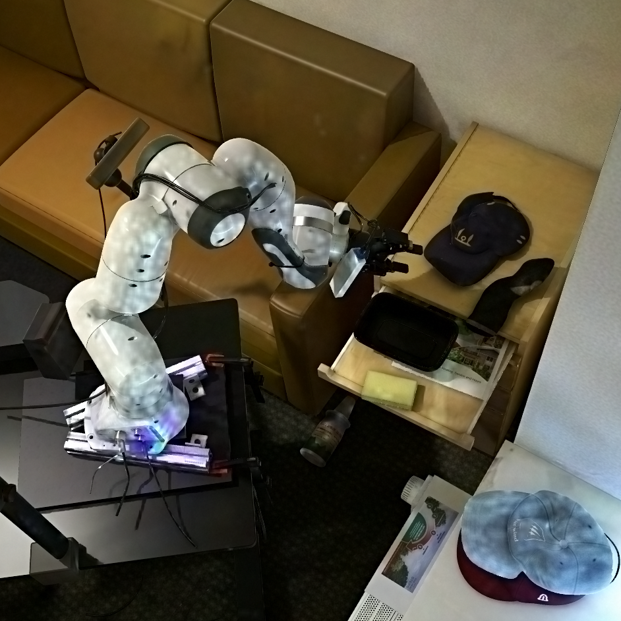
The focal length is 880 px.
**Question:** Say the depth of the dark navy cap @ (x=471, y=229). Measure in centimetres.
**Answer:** ~208 cm

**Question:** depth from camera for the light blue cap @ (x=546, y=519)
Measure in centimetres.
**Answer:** ~162 cm

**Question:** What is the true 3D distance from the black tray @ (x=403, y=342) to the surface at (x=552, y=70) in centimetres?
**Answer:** ~72 cm

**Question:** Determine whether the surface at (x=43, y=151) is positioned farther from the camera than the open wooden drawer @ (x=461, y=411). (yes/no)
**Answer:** yes

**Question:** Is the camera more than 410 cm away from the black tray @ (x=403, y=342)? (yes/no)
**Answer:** no

